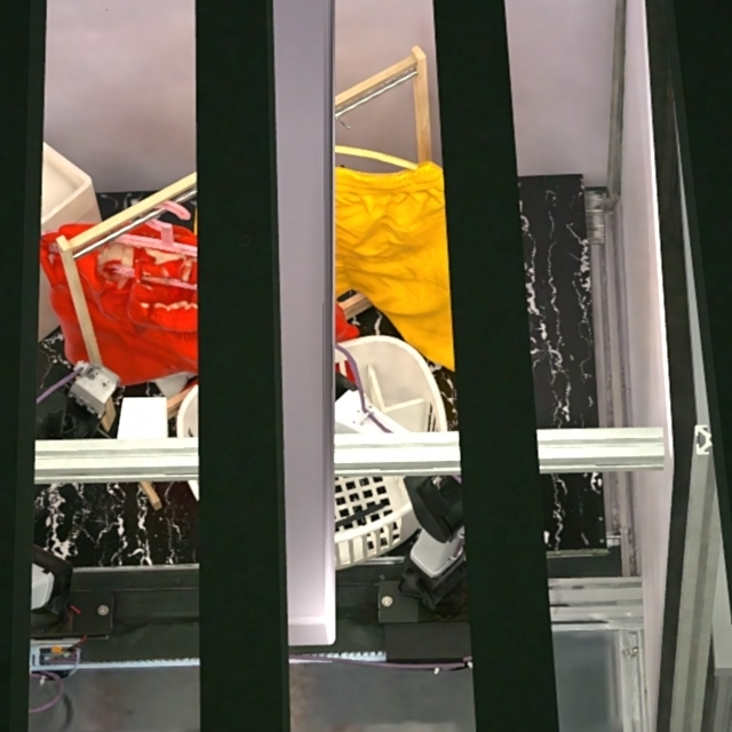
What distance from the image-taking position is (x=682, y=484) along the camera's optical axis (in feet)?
17.512

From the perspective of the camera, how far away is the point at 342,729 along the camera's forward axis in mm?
4309

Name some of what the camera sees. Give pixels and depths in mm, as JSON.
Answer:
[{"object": "yellow hanger", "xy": [414, 166], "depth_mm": 4261}, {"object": "wooden clothes rack", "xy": [152, 203], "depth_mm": 4088}, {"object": "pink hanger", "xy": [127, 238], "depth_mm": 4216}]

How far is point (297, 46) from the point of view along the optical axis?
2.413 metres

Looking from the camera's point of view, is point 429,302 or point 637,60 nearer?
point 637,60

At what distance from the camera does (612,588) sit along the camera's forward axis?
440.3 centimetres

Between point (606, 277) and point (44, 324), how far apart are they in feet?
3.059

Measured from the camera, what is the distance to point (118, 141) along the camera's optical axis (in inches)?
184.79

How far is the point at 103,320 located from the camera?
14.453 ft

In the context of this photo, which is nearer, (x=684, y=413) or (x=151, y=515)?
(x=151, y=515)

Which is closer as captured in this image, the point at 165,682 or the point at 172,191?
the point at 172,191

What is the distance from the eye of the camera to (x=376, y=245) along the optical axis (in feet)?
14.609

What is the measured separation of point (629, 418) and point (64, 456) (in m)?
1.394

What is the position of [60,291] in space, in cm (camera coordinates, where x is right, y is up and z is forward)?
(-46.9, 11.5, 436.9)

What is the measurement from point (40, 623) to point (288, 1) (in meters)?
2.099

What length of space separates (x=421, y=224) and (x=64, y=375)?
0.610 m

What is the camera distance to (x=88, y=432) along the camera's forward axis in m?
4.175

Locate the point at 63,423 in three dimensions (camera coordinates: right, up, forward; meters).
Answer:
(-0.438, -0.084, 4.129)
